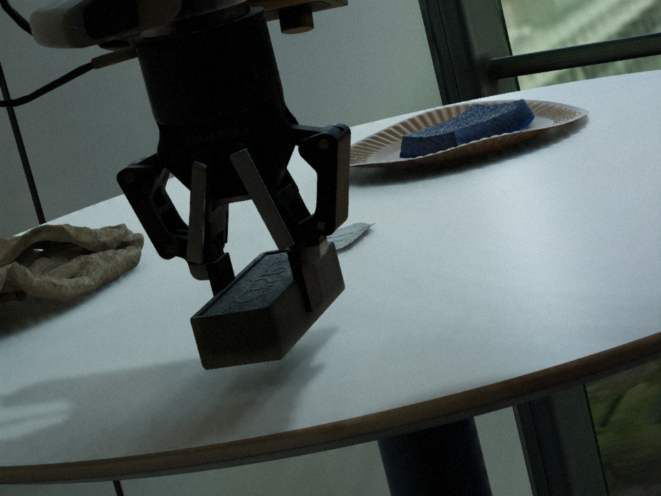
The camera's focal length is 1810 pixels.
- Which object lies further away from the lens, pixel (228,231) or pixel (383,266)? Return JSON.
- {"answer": "pixel (228,231)"}
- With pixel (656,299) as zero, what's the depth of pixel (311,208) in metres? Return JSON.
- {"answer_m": 0.47}
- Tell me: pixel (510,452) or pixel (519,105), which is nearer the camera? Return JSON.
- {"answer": "pixel (519,105)"}
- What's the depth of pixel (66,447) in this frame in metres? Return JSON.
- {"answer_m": 1.01}
